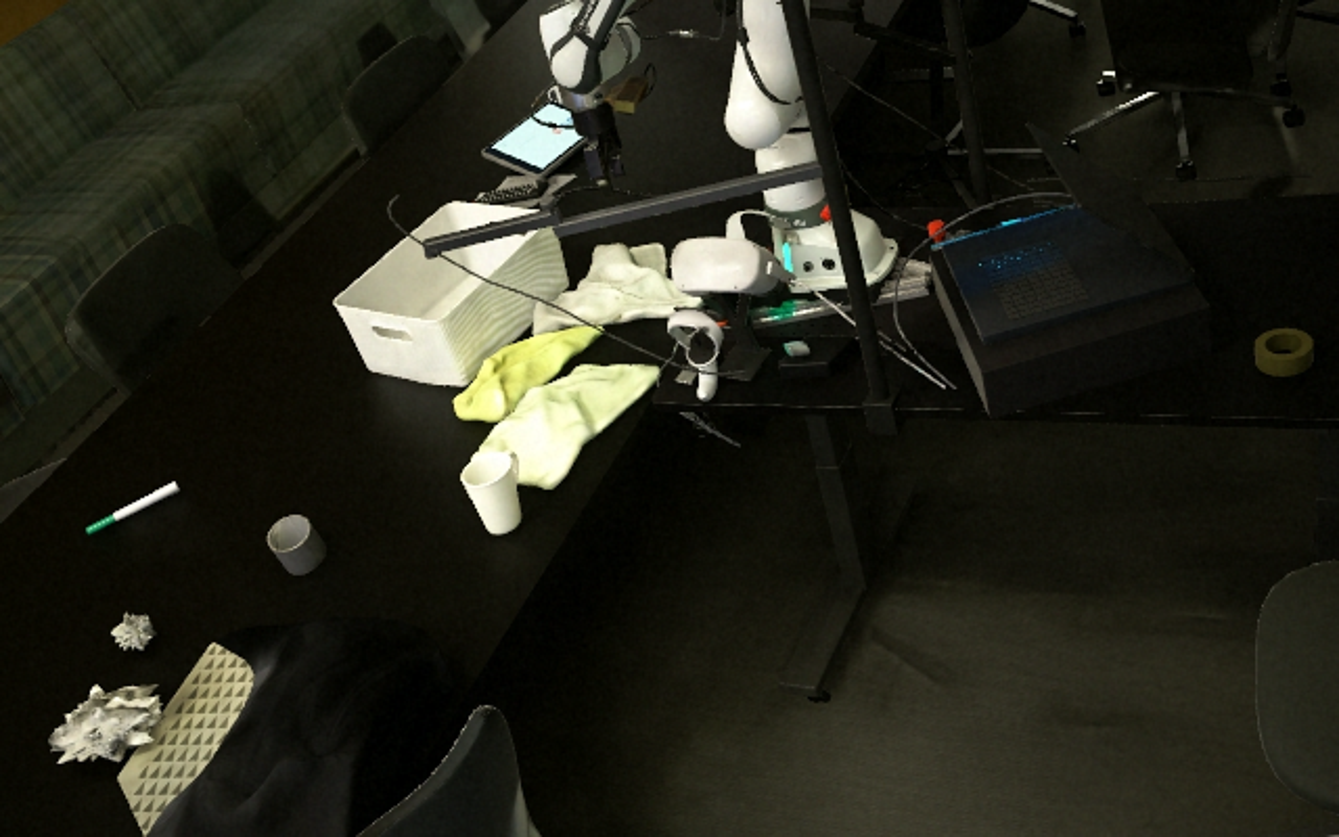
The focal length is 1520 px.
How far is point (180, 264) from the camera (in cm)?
375.9
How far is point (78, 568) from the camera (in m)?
2.75
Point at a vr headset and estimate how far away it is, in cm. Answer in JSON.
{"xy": [712, 254], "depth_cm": 248.5}
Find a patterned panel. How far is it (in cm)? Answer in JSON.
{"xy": [193, 722], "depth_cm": 228.7}
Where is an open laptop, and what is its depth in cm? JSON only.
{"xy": [1118, 260], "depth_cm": 239.2}
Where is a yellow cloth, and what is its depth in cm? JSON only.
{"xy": [532, 360], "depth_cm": 284.9}
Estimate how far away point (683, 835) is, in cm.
280.0
